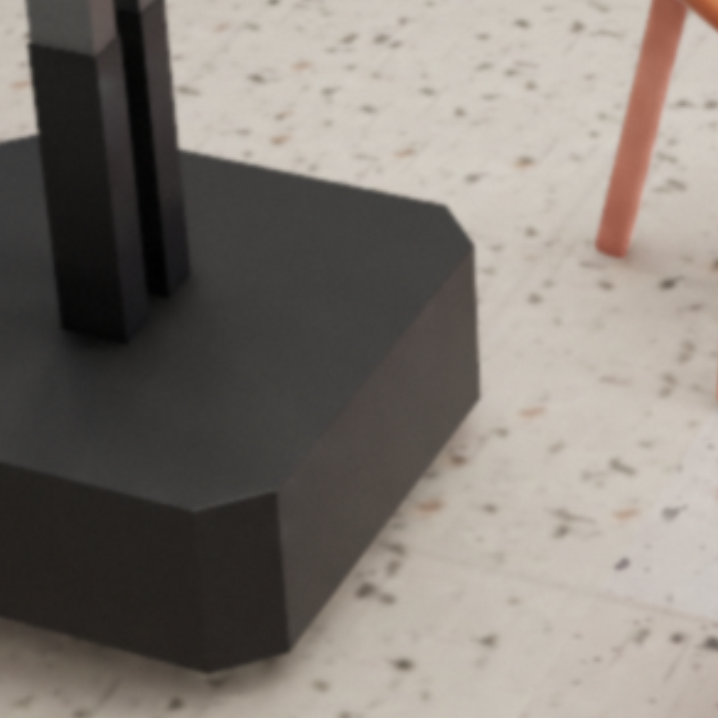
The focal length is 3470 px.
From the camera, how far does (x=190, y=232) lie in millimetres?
3851

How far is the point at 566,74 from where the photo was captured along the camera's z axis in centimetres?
458.2

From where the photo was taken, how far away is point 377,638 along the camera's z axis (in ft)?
11.96

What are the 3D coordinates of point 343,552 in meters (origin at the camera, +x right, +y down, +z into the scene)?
(-0.017, 0.202, 3.645)

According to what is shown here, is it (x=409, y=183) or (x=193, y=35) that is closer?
(x=409, y=183)

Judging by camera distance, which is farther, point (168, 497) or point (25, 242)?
point (25, 242)

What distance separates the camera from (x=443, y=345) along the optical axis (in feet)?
12.41

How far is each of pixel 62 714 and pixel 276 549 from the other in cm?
29.1

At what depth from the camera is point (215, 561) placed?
3.47 meters

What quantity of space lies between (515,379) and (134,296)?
0.55m

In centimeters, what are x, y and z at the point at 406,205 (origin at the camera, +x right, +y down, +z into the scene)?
(5.4, -17.2, 387.3)

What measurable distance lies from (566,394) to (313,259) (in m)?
0.38

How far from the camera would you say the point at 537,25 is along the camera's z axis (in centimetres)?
469.5

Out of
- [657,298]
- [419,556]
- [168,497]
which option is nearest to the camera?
[168,497]

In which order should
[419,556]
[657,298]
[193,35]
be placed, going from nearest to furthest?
[419,556] → [657,298] → [193,35]

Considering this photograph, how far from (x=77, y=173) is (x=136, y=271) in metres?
0.14

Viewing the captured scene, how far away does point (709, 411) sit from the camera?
12.938ft

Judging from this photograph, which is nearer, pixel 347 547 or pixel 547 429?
pixel 347 547

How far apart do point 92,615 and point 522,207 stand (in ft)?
3.25

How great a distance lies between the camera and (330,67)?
15.194ft

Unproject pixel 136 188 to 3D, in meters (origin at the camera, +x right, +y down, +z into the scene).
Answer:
(-0.236, -0.181, 3.677)

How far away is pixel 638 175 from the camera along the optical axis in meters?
4.13

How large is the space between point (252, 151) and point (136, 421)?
96.8cm
